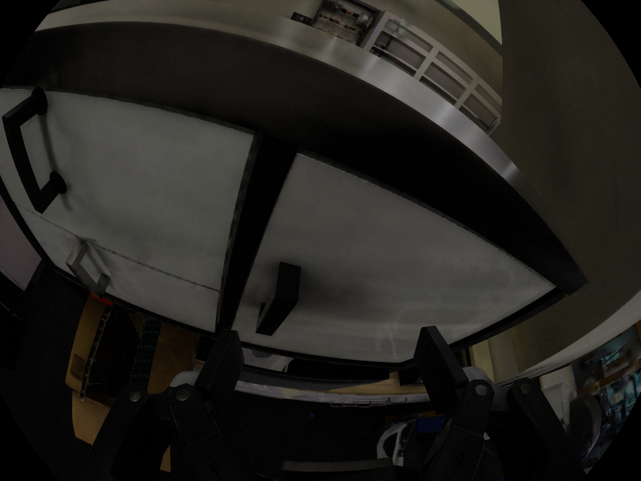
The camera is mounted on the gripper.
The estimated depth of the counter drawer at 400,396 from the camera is 0.83 m.
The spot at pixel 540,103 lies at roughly 0.46 m from the camera.
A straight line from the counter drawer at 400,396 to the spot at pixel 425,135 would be 1.05 m long.
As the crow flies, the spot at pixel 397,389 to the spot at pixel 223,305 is 0.86 m.
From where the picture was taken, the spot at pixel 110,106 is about 0.08 m away.
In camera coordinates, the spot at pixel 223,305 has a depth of 0.24 m.
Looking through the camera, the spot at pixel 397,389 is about 0.80 m away.
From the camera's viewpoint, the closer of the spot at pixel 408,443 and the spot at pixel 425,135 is the spot at pixel 425,135.
